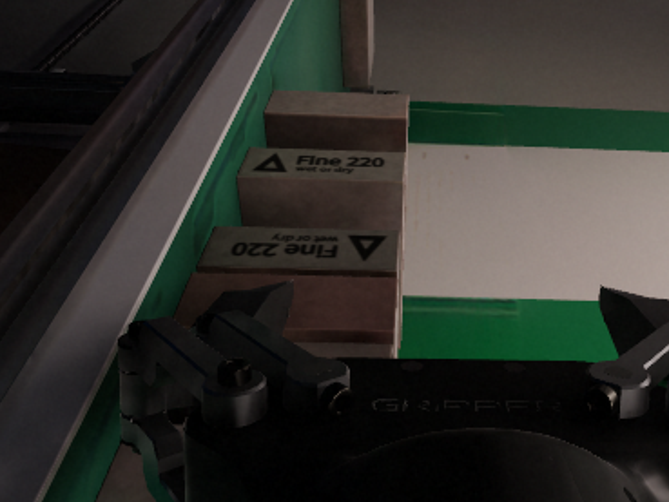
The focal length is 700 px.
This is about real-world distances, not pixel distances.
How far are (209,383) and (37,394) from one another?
0.242ft

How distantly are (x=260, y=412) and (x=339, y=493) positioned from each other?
0.028m

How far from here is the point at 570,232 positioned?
541 mm

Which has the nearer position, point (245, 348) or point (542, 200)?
point (245, 348)

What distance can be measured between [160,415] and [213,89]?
0.168 meters

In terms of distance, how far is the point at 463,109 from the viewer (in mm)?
708

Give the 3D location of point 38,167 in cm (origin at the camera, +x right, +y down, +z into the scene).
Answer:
(-26.6, -8.1, 70.0)

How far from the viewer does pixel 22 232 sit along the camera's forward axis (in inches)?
9.55

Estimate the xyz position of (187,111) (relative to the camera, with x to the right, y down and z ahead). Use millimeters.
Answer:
(-55, -55, 281)

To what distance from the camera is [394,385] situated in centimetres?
13.1

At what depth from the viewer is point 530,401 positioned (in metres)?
0.123

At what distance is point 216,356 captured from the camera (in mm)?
131

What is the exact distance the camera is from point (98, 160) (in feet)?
0.902

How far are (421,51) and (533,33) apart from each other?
201mm

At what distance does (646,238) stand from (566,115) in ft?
0.690

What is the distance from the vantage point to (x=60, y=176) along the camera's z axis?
0.877ft

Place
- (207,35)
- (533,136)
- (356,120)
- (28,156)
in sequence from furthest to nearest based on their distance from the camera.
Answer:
1. (28,156)
2. (533,136)
3. (207,35)
4. (356,120)

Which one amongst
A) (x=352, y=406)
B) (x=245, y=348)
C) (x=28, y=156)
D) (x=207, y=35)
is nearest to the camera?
(x=352, y=406)

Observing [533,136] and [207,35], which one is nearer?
[207,35]

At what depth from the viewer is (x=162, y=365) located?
0.465 ft

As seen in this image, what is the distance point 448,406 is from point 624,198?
1.680 feet

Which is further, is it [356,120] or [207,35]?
[207,35]

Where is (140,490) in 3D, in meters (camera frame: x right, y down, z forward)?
(-0.044, 0.055, 0.185)
